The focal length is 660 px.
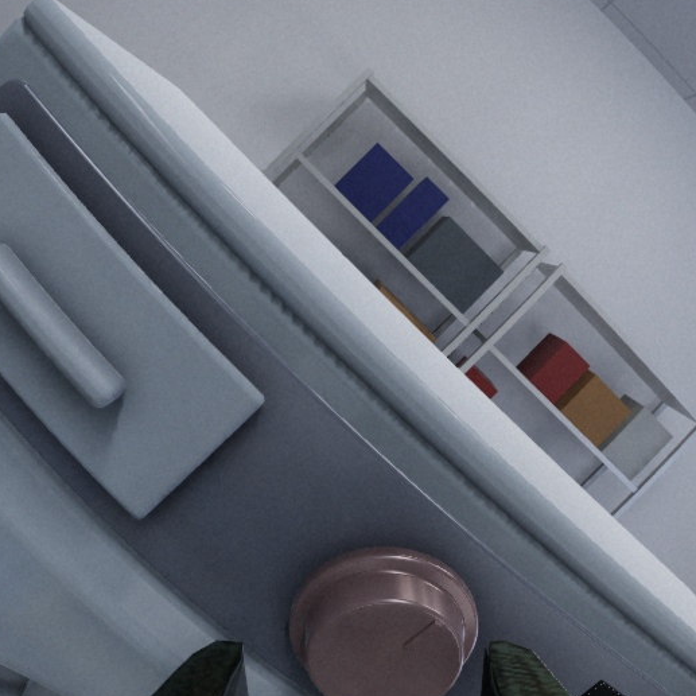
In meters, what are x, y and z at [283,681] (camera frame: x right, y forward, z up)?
(-0.019, 0.179, -0.100)

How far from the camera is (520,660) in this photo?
13.5 cm

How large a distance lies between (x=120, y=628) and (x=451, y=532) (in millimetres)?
90

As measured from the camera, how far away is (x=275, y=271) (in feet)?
0.507

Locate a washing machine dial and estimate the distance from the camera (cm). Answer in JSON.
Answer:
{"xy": [374, 602], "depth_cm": 14.9}

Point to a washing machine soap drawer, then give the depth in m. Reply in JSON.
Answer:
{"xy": [164, 377], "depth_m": 0.155}

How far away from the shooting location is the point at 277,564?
0.168 metres

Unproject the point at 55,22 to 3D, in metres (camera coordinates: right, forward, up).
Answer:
(-0.078, 0.145, 0.081)

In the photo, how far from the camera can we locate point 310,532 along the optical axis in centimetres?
16.6

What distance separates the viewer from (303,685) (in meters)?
0.176

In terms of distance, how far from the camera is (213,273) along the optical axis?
0.158 metres

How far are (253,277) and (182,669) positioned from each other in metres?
0.094

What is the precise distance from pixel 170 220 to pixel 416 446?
8.3cm

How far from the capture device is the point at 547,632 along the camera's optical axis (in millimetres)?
170

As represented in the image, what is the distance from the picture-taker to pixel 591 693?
173 millimetres

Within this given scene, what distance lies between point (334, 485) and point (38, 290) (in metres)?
0.087
